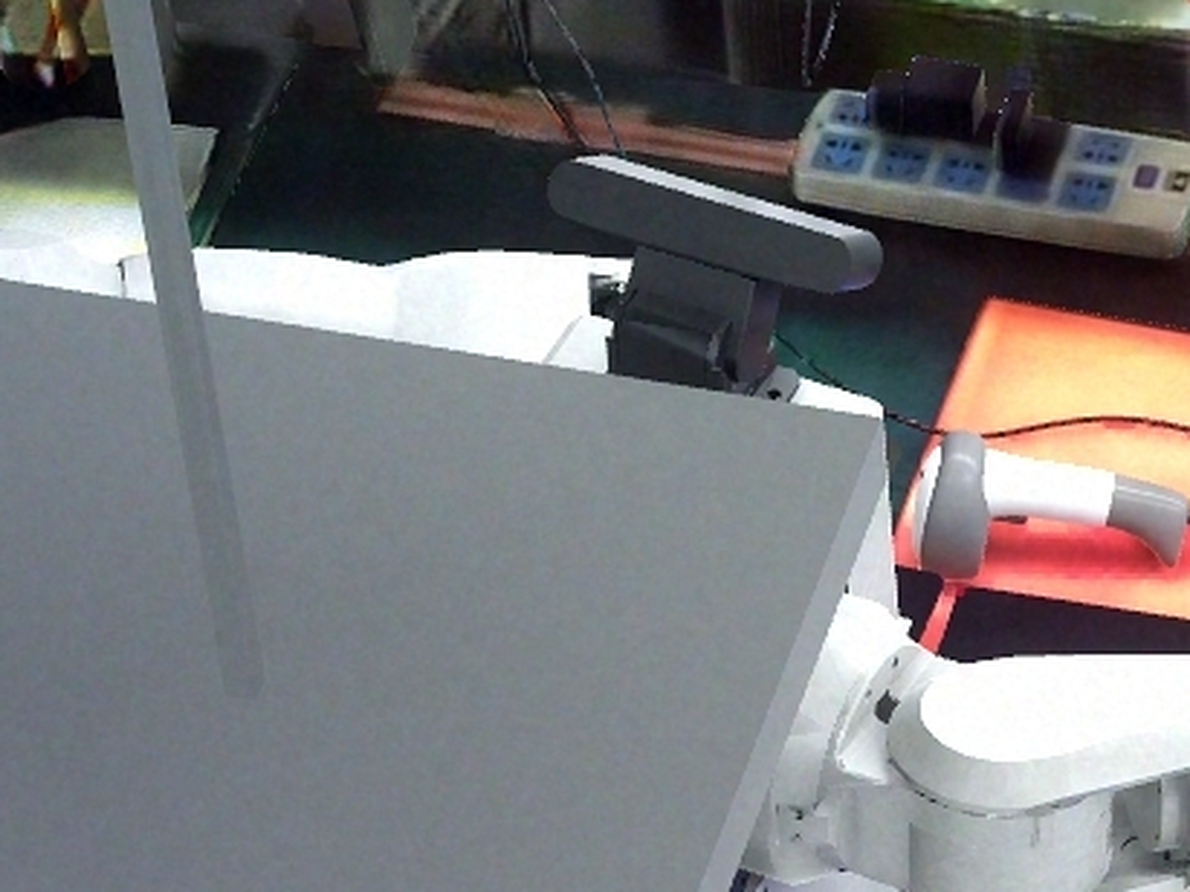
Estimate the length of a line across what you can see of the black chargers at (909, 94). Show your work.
Physical size ≈ 7.8 cm
Opposite edges: (869, 90), (984, 103)
Apparent size = sqrt((984 - 869)^2 + (103 - 90)^2) = 116 px
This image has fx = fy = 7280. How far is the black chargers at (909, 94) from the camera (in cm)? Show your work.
Depth = focal length * physical size / apparent size = 7280 * 7.8 / 116 = 489.5 cm
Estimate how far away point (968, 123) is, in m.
4.848
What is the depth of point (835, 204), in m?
4.861
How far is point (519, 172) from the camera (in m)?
4.911
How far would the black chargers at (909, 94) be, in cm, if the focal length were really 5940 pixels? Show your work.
Depth = focal length * physical size / apparent size = 5940 * 7.8 / 116 = 399.4 cm
